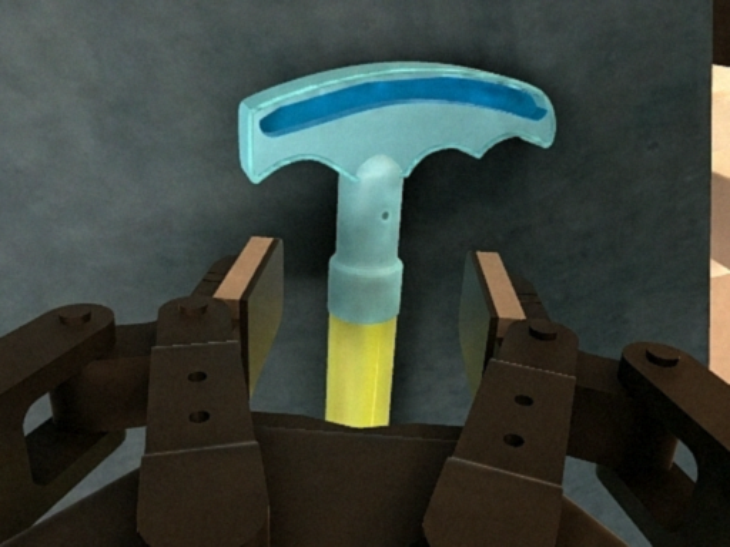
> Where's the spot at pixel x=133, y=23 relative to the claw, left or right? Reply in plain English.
With the gripper as reference, the spot at pixel x=133, y=23 sits to the left.
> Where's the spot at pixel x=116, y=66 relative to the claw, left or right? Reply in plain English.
With the gripper as reference, the spot at pixel x=116, y=66 sits to the left.
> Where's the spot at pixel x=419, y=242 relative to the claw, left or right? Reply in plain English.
With the gripper as reference, the spot at pixel x=419, y=242 sits to the right.
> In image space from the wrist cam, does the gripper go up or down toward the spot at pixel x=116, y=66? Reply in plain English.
Seen from the hand camera, aiming at the spot at pixel x=116, y=66 calls for a shift up.
